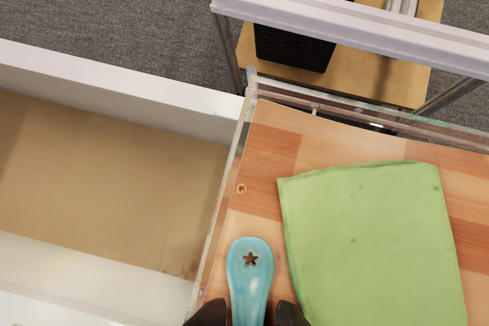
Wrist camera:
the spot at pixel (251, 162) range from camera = 0.159 metres.
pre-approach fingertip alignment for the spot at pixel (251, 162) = 0.001 metres to the left; 0.098 metres up.
